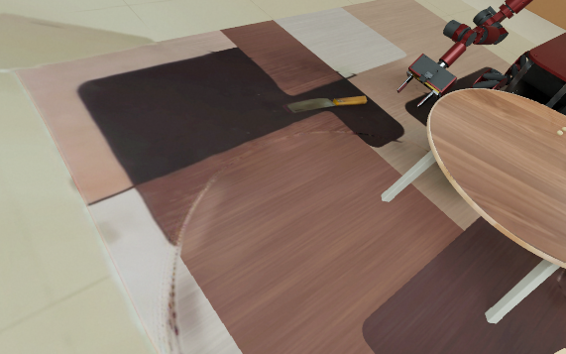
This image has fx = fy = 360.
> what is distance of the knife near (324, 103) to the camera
1.40 m
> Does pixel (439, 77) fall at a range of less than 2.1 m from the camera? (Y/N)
Y
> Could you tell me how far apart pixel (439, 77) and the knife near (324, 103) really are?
0.42 m
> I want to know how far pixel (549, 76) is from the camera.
1.47 m
